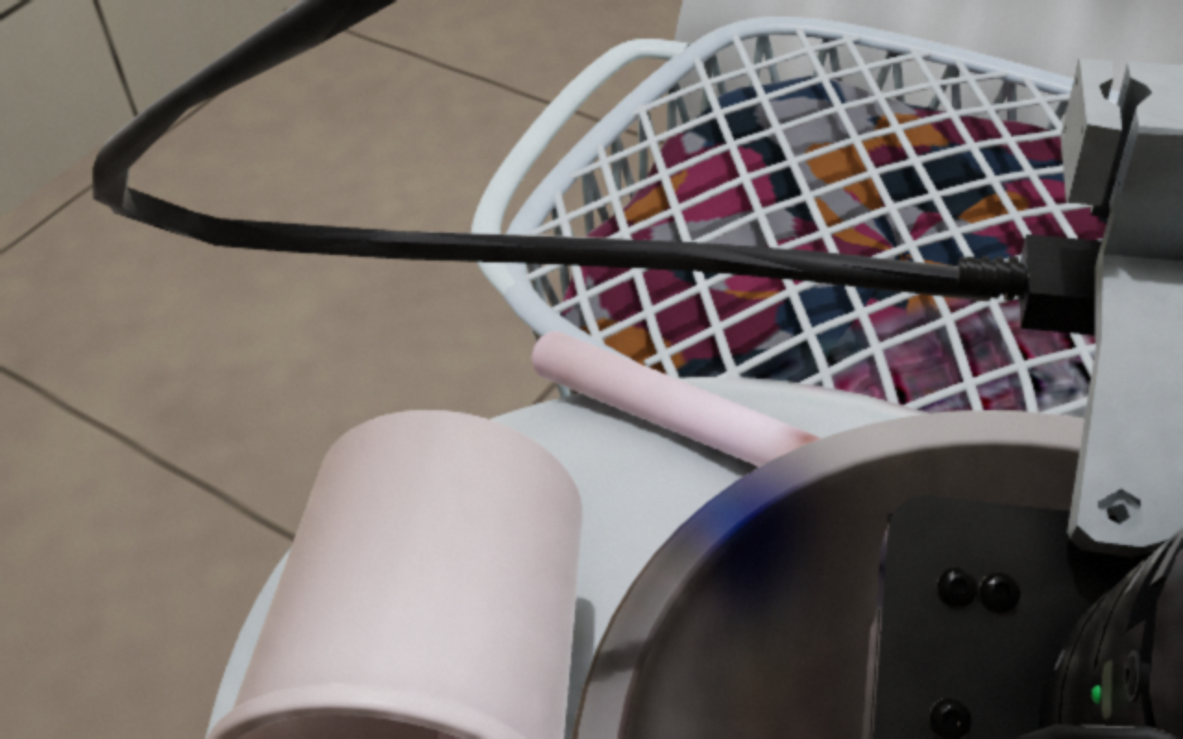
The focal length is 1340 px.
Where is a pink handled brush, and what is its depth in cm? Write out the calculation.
Position in the image: (620, 387)
Endpoints: (663, 426), (682, 381)
Apparent size = √((682 - 663)² + (426 - 381)²) = 49 px
Physical size ≈ 2.0 cm
Depth = focal length × physical size / apparent size = 1340 × 2.0 / 49 = 54.7 cm
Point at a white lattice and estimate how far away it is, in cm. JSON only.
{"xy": [1032, 76], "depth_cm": 82.3}
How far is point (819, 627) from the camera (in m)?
0.339
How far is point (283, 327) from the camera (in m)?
1.198
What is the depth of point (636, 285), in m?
0.719
